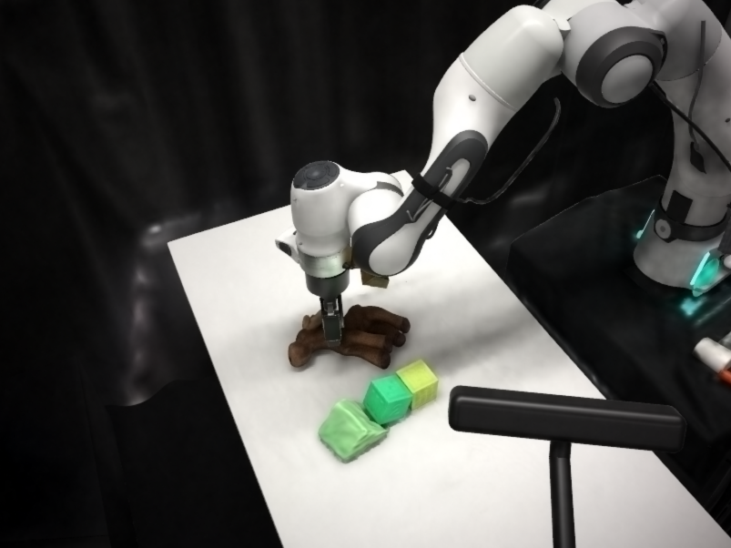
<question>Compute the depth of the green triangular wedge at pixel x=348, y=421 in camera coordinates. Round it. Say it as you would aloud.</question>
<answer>One hundred seven centimetres</answer>
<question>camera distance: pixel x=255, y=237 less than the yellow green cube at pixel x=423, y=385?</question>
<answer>No</answer>
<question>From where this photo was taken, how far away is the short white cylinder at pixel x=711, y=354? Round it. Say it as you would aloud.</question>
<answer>One hundred ten centimetres</answer>
